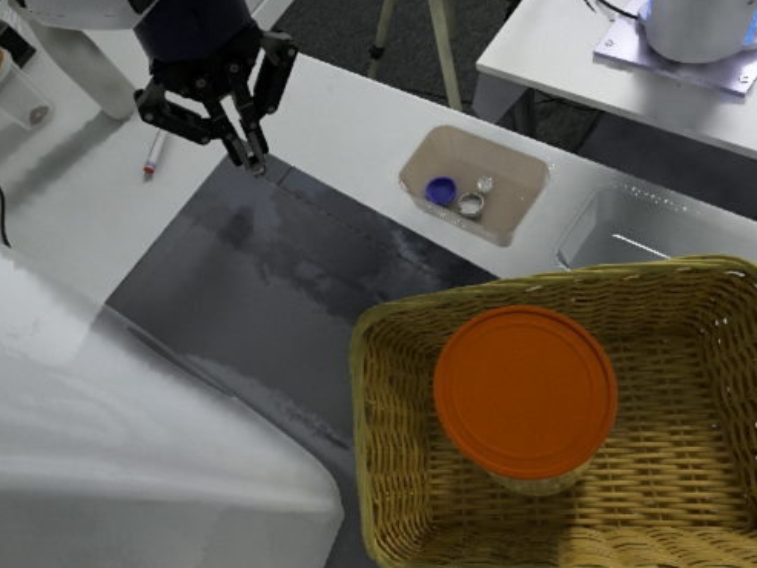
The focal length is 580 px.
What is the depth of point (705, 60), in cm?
86.7
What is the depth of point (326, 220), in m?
0.489
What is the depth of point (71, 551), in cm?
14.4
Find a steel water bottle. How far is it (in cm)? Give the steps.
Location: (82, 52)
Opposite edges: (69, 78), (99, 47)
Apparent span = sqrt((99 - 69)^2 + (78 - 47)^2) = 43 px
Real span: about 7.0 cm
Distance from the camera = focal length * real span / apparent span = 580 * 7.0 / 43 = 94.4 cm
